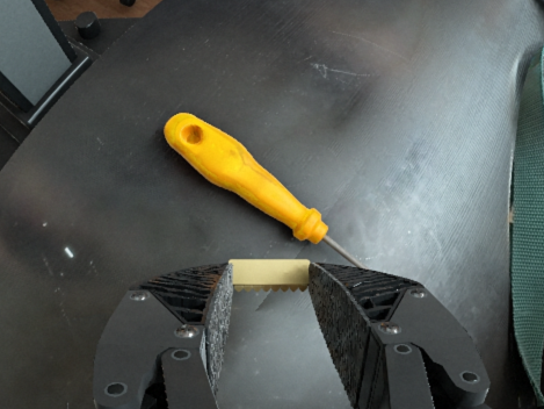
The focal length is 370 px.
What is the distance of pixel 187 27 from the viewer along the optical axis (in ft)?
0.74

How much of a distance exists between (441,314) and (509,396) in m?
0.19

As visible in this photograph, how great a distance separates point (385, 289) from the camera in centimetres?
10.4

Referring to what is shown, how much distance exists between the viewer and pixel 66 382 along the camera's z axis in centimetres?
16.7

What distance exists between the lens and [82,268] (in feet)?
0.60

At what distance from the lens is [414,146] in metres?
0.22

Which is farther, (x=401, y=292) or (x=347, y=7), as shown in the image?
(x=347, y=7)

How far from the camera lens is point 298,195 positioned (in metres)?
0.21

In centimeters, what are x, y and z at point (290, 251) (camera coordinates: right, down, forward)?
(1.0, 2.5, 19.9)

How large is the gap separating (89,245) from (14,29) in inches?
18.19

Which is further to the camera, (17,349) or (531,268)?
(531,268)

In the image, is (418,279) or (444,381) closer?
(444,381)

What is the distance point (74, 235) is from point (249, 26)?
0.564 feet

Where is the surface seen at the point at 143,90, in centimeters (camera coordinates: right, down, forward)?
(-7.7, -7.1, 21.1)

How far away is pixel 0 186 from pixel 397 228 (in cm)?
24.3

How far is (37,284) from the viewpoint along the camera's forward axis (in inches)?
7.00

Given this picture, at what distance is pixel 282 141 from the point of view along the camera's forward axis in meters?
0.21
